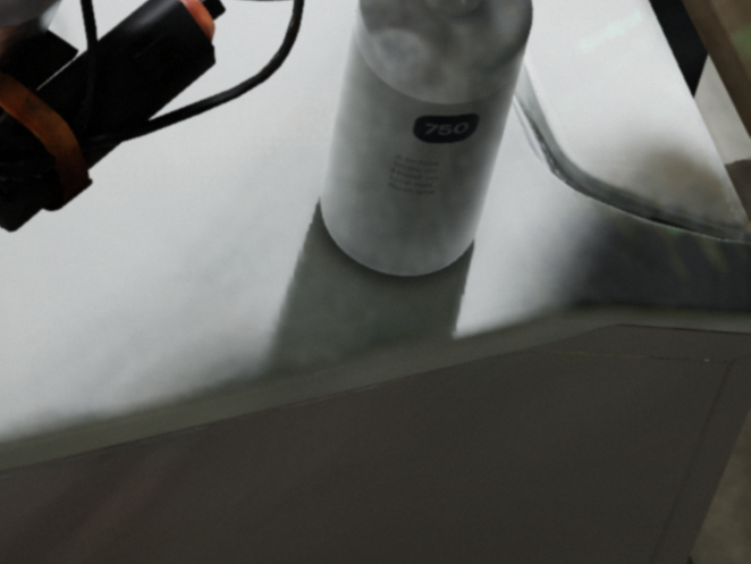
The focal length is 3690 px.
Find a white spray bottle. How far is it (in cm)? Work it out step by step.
Position in the image: (406, 72)
Endpoints: (340, 87), (505, 122)
Apparent size = sqrt((505 - 340)^2 + (122 - 87)^2) = 169 px
Actual size: about 8.3 cm
Depth = focal length * actual size / apparent size = 3690 * 8.3 / 169 = 181.2 cm
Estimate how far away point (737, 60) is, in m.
2.17
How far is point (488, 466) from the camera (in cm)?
204.1
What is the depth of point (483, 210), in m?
1.94
